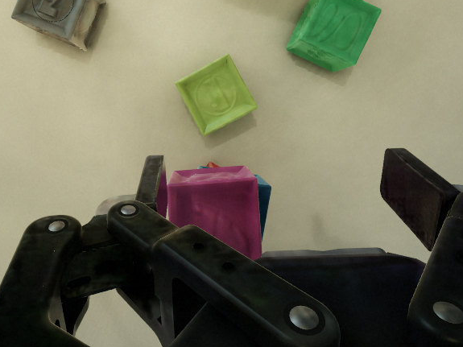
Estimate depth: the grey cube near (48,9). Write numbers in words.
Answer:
Three hundred forty-two millimetres
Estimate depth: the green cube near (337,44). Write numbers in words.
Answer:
Three hundred forty-two millimetres
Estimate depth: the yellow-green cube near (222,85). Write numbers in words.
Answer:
Three hundred forty-three millimetres
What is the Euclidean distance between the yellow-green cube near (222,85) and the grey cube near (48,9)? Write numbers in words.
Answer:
One hundred sixty-six millimetres
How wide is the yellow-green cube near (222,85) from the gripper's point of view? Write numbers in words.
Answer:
Fifty-three millimetres
